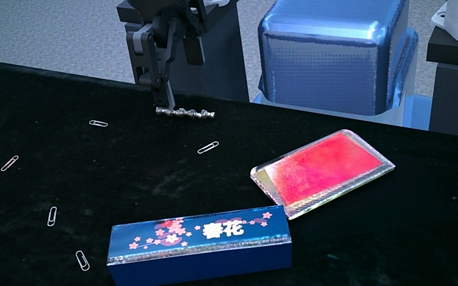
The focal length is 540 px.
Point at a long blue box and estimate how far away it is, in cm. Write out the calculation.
Location: (231, 239)
Edge pixels: (107, 259), (290, 236)
Size in the image = √((290 − 107)² + (259 − 236)²) = 184 px
True size ≈ 16.0 cm
Depth = focal length × true size / size in the image = 540 × 16.0 / 184 = 47.0 cm
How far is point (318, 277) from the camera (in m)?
0.476
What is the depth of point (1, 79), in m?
0.820
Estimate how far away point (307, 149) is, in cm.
58.8
